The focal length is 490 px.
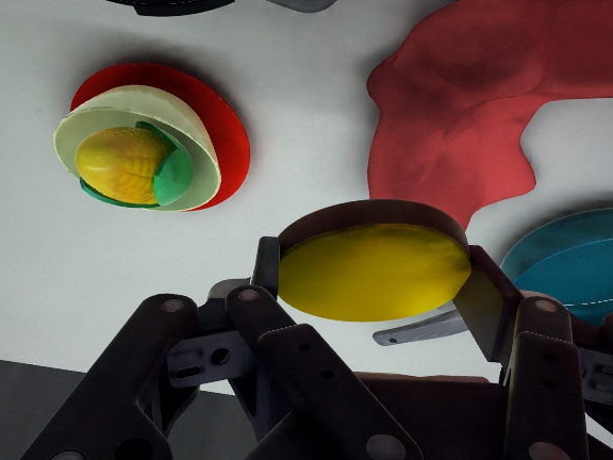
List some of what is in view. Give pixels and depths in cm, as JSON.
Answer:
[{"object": "yellow disc", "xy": [309, 281], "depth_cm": 16.5}]

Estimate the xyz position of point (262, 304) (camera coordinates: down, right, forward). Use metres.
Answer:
(0.018, -0.011, 0.120)

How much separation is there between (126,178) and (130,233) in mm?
150

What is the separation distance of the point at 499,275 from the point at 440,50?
0.101 meters

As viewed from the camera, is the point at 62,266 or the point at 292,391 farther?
the point at 62,266

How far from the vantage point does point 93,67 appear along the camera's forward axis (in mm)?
247

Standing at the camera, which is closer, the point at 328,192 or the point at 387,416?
the point at 387,416

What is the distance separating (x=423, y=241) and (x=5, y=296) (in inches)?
15.97

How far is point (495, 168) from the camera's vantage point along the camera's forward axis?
10.31 inches

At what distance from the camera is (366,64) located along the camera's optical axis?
0.237 meters

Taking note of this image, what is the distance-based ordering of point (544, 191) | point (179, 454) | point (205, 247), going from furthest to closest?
point (179, 454)
point (205, 247)
point (544, 191)

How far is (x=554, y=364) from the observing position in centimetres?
9.8

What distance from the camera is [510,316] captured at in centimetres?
13.5

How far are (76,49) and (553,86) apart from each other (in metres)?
0.219

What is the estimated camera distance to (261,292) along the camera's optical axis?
0.410 ft

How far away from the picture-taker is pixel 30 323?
0.447 metres

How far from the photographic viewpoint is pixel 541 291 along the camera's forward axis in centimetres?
35.4

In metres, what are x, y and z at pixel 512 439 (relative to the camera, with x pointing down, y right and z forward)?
(0.034, 0.033, 0.081)
